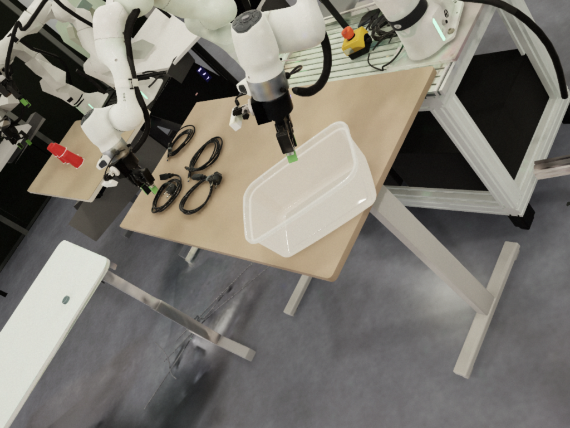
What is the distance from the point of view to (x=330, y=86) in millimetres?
1682

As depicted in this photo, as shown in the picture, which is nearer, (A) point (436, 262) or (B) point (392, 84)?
(B) point (392, 84)

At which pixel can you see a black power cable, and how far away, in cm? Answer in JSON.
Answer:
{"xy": [173, 191], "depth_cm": 197.6}

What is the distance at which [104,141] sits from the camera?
190.1 cm

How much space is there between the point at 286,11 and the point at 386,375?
1389 mm

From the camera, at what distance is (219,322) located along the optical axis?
2.89m

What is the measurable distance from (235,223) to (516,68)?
3.702 feet

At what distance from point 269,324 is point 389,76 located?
1.48 metres

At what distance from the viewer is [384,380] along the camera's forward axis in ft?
6.76

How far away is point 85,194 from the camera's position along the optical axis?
2984 mm

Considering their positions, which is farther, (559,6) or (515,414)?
(559,6)

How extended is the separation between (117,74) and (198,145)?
0.39 m

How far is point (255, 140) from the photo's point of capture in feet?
5.95

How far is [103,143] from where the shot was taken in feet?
6.25

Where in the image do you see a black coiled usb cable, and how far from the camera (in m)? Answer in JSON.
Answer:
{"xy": [180, 147], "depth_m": 2.152}

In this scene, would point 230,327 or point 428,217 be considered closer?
point 428,217

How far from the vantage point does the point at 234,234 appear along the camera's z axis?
159.4 centimetres

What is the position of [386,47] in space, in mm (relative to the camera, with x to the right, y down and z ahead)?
(336, -555, 1867)

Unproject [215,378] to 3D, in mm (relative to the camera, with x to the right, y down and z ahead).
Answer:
(-331, 785, 2678)
